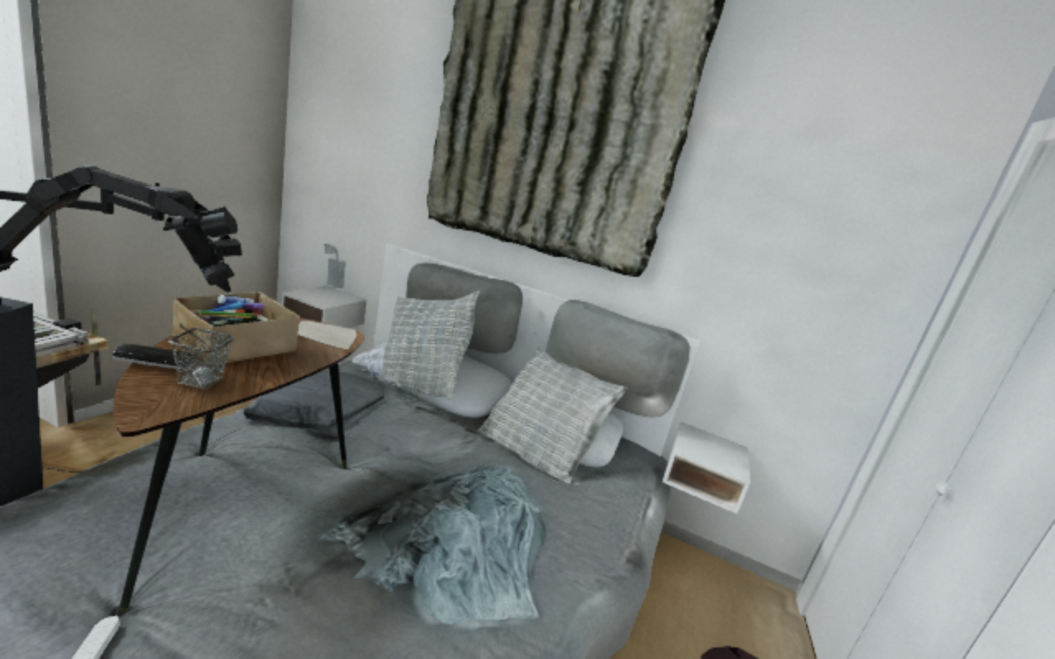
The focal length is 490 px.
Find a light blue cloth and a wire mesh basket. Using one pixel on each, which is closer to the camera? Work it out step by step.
Light blue cloth: at (427, 539), depth ≈ 136.9 cm
Wire mesh basket: at (188, 381), depth ≈ 110.4 cm
Comparison: 110.4 < 136.9
Closer to the camera: wire mesh basket
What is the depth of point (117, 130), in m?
2.077
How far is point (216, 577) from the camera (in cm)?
118.2
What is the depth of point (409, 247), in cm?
265.8
